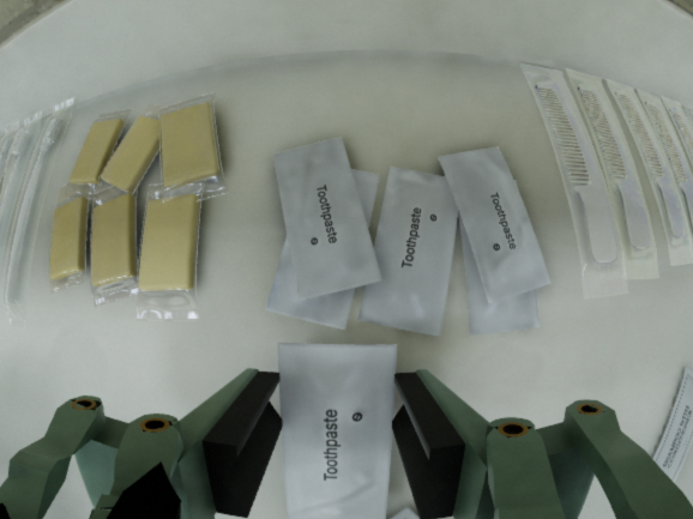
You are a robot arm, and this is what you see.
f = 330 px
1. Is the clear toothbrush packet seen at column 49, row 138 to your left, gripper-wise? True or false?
true
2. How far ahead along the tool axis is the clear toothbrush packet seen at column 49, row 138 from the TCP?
7.4cm
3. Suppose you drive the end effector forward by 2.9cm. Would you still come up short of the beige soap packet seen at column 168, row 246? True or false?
true
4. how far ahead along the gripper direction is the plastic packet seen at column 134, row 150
6.6cm
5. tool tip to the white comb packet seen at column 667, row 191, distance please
26.9cm
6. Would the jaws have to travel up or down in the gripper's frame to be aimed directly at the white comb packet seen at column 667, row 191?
up
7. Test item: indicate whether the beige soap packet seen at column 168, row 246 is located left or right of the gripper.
left
